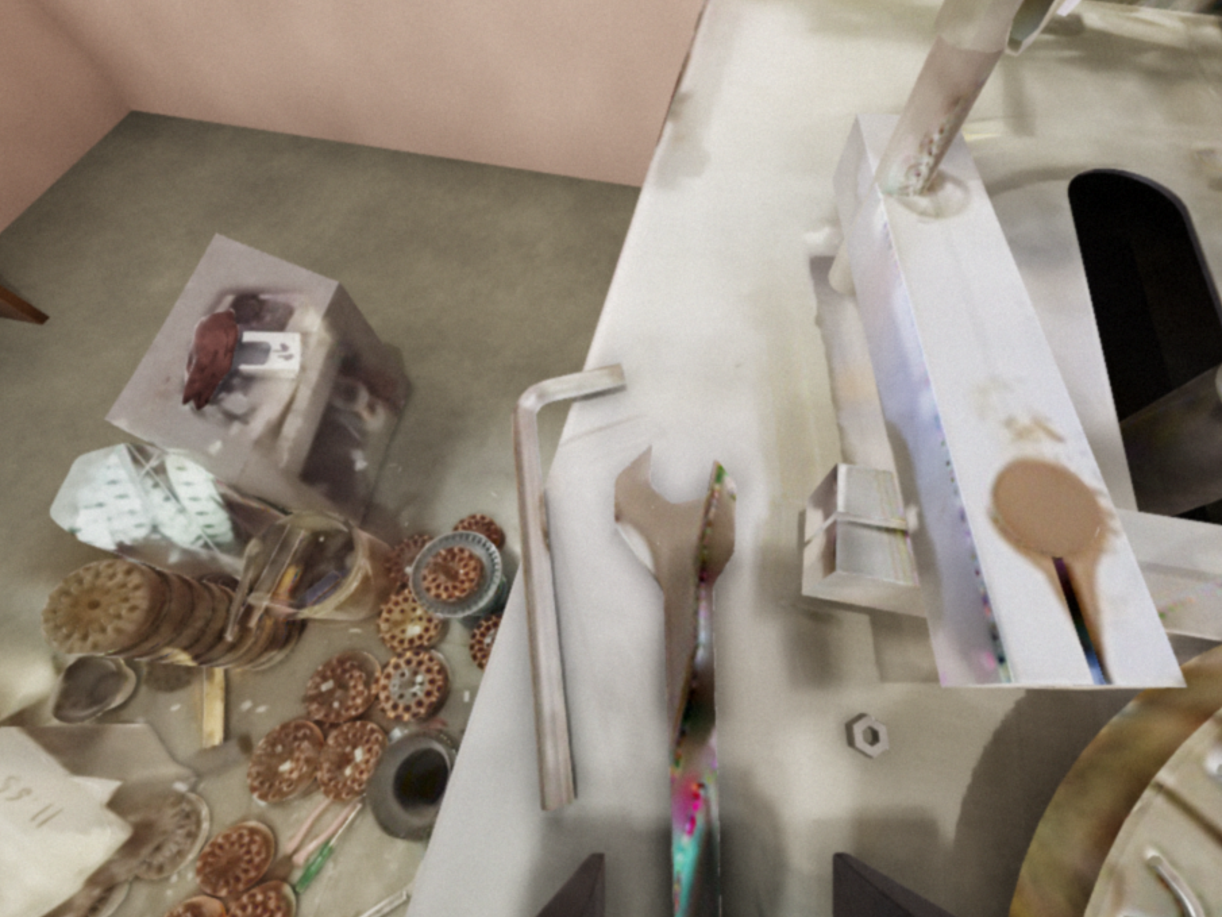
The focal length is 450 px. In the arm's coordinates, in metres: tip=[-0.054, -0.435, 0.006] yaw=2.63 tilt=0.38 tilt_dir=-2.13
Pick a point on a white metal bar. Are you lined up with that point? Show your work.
White metal bar: at (944, 341)
Going straight down, the gripper lands at: (709, 863)
Gap right in the image ≈ 0.051 m
Gap up in the image ≈ 0.108 m
Image right, in the arm's axes = (cos(yaw), sin(yaw)) = (cos(2.63), sin(2.63)) = (-0.872, 0.490)
Image up, in the arm's axes = (-sin(yaw), cos(yaw)) = (-0.490, -0.872)
Move = gap right × image right + gap up × image up = 0.051 × (-0.872, 0.490) + 0.108 × (-0.490, -0.872) = (-0.097, -0.069) m
New position = tip + move = (-0.054, -0.435) + (-0.097, -0.069) = (-0.151, -0.504) m
Length of the move = √((-0.097)² + (-0.069)²) = 0.119 m
Lined up (within 0.02 m)? 0.119 ≥ 0.02, so no
